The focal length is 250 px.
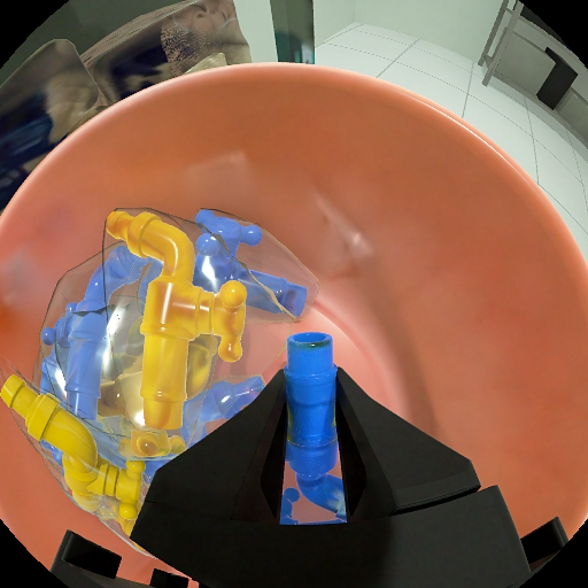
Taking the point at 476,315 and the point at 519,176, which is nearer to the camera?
the point at 519,176

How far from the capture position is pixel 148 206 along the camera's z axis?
12.9cm

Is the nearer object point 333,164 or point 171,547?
point 171,547

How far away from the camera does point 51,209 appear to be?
0.10 meters

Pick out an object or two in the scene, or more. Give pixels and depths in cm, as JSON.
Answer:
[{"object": "blue tap", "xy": [312, 378], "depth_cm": 9.2}, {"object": "yellow tap", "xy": [101, 488], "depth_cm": 7.7}, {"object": "bagged tap", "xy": [176, 342], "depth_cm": 9.2}]

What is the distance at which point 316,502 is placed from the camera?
9.9 centimetres

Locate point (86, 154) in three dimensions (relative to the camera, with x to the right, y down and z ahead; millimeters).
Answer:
(-115, -77, 93)

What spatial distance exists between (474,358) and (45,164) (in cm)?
25.2

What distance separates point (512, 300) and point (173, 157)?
17.4 centimetres

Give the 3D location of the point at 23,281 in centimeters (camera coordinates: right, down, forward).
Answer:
(-17.9, -0.8, 10.0)

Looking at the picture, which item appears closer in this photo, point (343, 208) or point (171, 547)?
point (171, 547)

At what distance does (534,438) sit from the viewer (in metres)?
0.06

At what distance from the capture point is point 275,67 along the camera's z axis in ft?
0.26

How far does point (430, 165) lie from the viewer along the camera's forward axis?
81 millimetres

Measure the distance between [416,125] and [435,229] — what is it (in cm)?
4.4

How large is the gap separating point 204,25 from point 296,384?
1.109 feet

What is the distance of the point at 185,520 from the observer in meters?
0.03

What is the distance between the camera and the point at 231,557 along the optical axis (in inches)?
0.96
